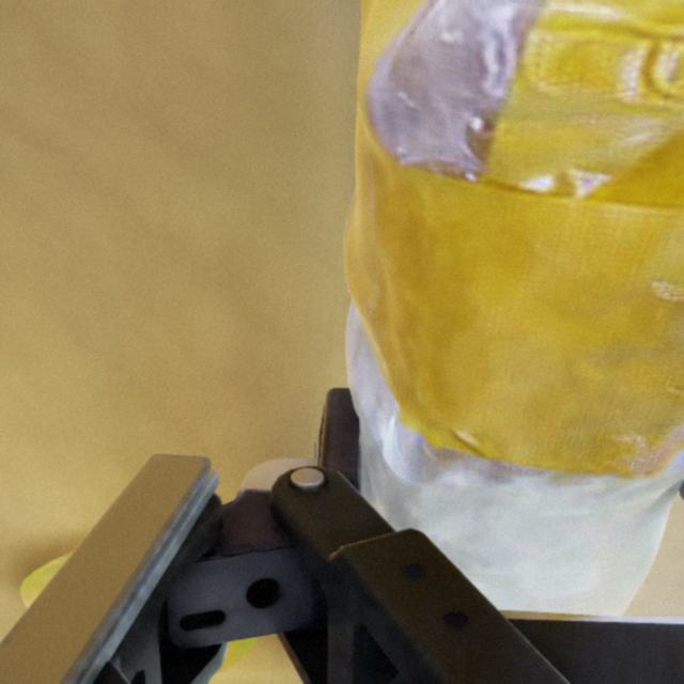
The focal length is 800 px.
what is distance of the spot at (x=484, y=323) to the camera
105 mm from the camera.

The spot at (x=439, y=593) from the spot at (x=312, y=546), distance?
Estimated: 22 mm.

Okay, the spot at (x=29, y=577) versus the spot at (x=664, y=293): which one's closer to the camera?
The spot at (x=664, y=293).

I'd like the distance from the camera to the spot at (x=265, y=633).
The spot at (x=265, y=633) sits about 118 mm away.

How far into the scene is the spot at (x=439, y=593), counting from the camera?
87 mm or so.

Tell me how far into the scene the spot at (x=312, y=546) sits, measured from the camera.
The spot at (x=312, y=546) sits about 104 mm away.

